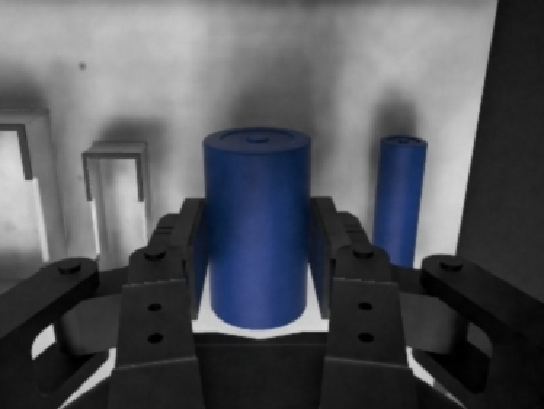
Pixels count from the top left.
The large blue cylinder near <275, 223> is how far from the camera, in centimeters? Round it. 14 cm
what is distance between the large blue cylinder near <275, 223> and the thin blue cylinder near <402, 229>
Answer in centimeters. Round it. 5 cm
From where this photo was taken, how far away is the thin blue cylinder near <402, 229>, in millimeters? 166 mm
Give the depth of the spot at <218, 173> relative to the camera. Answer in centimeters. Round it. 14 cm
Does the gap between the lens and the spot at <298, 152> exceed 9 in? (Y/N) N
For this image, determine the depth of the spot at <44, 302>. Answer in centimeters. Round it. 10 cm
